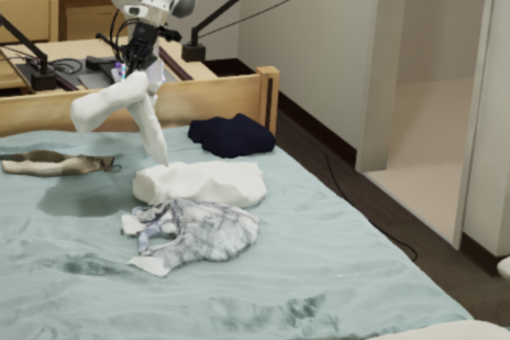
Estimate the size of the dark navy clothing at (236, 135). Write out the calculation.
Physical size ≈ 25.9 cm
Edge pixels: (193, 141), (270, 131)
Size in the image = sqrt((270 - 193)^2 + (141 - 131)^2) = 78 px
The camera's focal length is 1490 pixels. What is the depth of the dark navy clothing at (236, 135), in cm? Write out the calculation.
Distance = focal length * physical size / size in the image = 1490 * 25.9 / 78 = 494.8 cm
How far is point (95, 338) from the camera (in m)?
3.773
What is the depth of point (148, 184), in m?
4.532
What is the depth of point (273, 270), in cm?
416.0
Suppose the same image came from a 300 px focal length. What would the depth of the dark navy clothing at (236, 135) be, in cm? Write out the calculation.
Distance = focal length * physical size / size in the image = 300 * 25.9 / 78 = 99.6 cm
